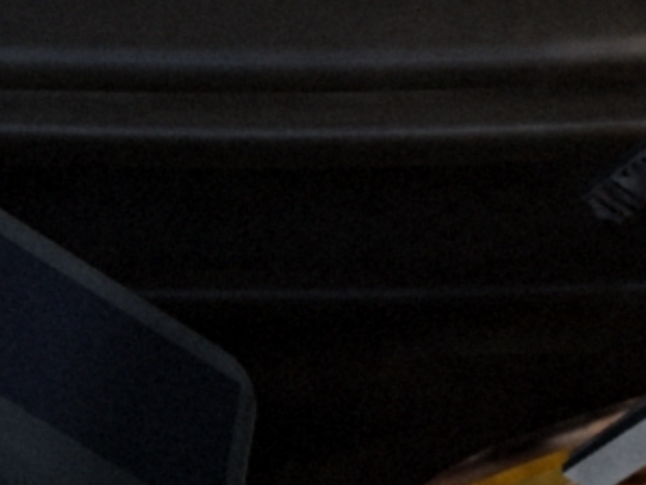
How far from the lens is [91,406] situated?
1.50m

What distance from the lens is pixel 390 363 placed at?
1577mm

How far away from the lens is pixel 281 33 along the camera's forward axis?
1601 mm

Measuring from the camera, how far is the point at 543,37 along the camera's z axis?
5.184 ft

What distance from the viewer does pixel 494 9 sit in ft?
5.22

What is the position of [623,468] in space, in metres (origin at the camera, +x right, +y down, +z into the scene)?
(0.078, 0.059, 1.351)

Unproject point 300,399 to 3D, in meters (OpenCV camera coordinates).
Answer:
(-0.007, 0.047, 1.574)

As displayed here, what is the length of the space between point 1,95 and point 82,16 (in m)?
0.04

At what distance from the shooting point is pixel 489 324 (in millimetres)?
1669

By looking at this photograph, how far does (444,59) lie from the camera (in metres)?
1.58

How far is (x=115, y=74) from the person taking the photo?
63.34 inches

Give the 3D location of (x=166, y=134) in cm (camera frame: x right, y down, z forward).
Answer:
(-4.8, -3.3, 160.3)

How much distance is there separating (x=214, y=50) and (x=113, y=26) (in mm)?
35

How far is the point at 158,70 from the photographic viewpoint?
1.60 m
